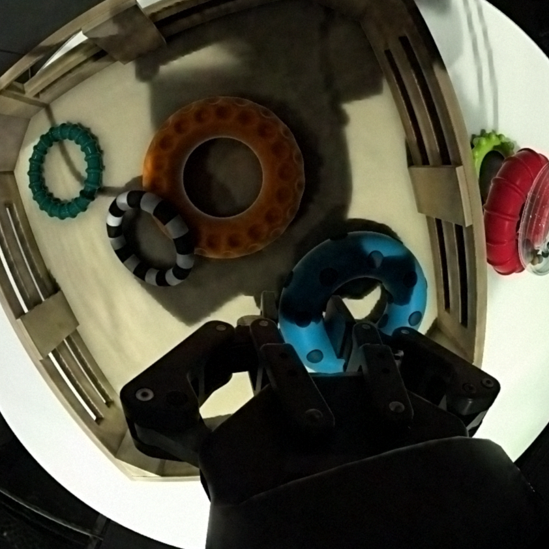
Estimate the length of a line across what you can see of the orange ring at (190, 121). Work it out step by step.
Physical span ~ 8.5 cm
Opposite edges: (176, 111), (279, 236)
Span in pixels = sqrt((279 - 176)**2 + (236 - 111)**2) = 162 px
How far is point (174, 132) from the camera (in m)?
0.135
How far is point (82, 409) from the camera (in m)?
0.157
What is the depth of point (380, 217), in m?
0.164
